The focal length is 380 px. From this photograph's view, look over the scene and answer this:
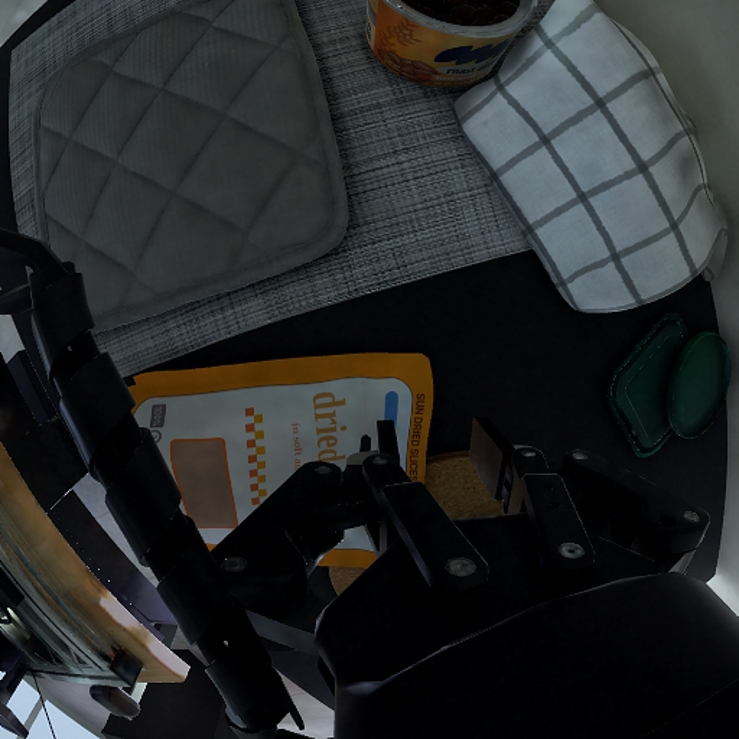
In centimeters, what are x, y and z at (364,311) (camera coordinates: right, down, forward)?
(-0.3, -3.3, 21.4)

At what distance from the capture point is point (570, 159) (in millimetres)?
158

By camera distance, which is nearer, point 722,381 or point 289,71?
point 289,71

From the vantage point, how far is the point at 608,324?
0.22 meters

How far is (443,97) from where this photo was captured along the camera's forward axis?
18.3 cm

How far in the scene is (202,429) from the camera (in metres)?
0.19

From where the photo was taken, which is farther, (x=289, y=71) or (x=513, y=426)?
(x=513, y=426)

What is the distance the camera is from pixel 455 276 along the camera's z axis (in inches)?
8.29

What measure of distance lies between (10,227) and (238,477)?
26.5 centimetres

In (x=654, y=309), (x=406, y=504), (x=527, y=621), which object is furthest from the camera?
(x=654, y=309)

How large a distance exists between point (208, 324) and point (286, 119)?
0.13m

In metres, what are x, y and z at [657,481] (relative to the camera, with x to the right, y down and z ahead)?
(0.246, 0.096, 0.253)

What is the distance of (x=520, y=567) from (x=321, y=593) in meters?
0.24

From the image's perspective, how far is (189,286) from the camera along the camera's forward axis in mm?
197

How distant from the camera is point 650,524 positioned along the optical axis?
0.08 metres

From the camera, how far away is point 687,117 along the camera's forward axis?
0.14 m

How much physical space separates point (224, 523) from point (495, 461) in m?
0.16
